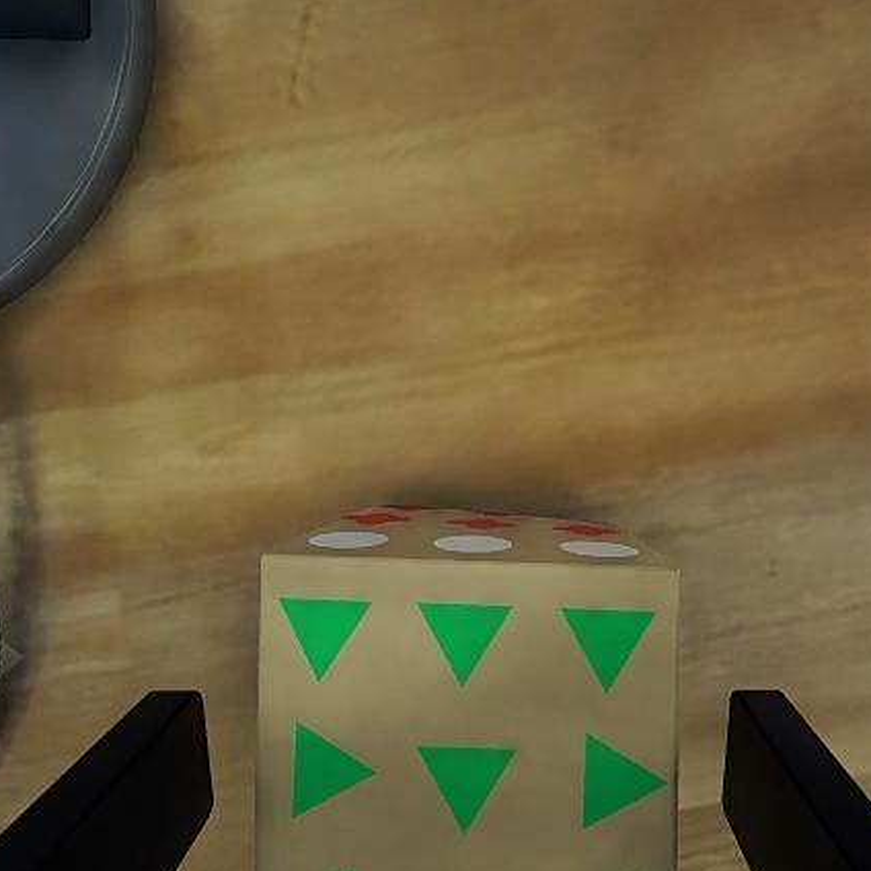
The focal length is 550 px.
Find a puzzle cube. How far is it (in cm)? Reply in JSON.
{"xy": [438, 769], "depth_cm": 7.1}
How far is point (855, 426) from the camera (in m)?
0.128
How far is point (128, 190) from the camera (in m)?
0.128
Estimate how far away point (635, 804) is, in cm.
7.1
